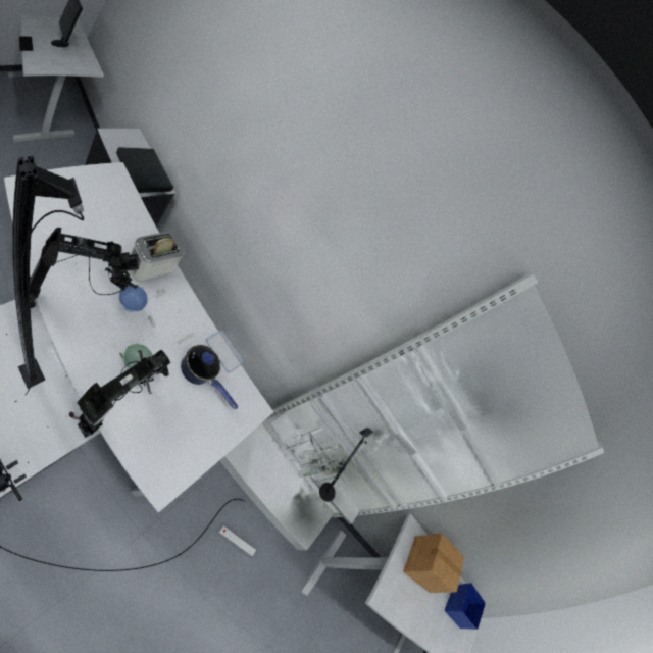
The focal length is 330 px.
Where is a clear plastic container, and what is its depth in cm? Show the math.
Position in the image: (218, 345)
Endpoints: (210, 331), (236, 368)
Apparent size = √((236 - 210)² + (368 - 331)²) = 45 px
True size ≈ 22.0 cm
Distance from the camera = focal length × true size / apparent size = 330 × 22.0 / 45 = 161.3 cm
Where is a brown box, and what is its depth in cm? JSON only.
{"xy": [424, 563], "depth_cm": 163.0}
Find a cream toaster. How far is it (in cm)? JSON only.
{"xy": [149, 261], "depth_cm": 129.5}
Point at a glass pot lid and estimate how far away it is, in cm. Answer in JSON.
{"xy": [205, 367], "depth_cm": 136.7}
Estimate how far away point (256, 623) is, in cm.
151.4
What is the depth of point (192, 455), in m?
1.228
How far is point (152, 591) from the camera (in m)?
1.253
